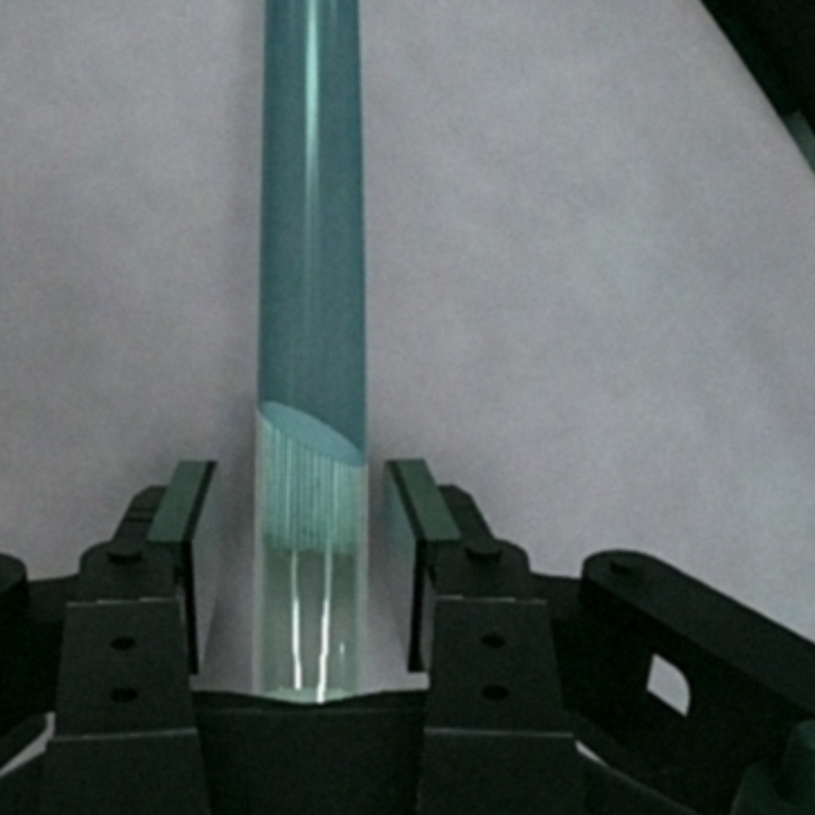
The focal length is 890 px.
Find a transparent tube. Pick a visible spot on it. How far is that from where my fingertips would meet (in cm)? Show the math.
Where the fingertips would meet: at (301, 525), depth ≈ 15.1 cm
Transparent tube: at (312, 640), depth ≈ 14.3 cm
Forward = object depth − fingertip depth = 14.3 − 15.1 = -0.8 cm
Right of the fingertips ≈ 0.2 cm
Down from the fingertips ≈ 1.8 cm
Distance = √(forward² + right² + down²) = √((-0.8)² + 0.2² + 1.8²) = 2.0 cm
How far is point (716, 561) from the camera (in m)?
0.163
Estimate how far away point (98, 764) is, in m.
0.060
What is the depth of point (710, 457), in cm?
16.7
